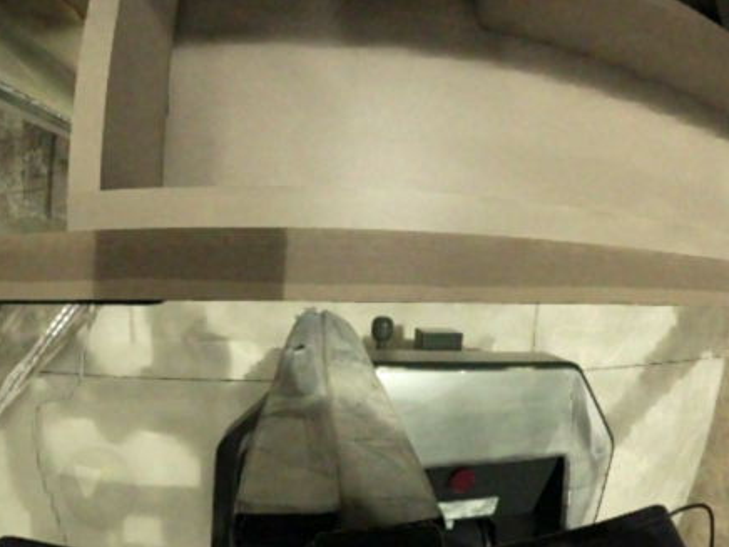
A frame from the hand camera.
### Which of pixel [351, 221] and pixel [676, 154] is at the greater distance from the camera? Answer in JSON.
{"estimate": "pixel [676, 154]"}

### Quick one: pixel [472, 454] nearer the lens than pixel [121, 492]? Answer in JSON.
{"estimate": true}

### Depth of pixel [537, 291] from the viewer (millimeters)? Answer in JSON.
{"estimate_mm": 118}

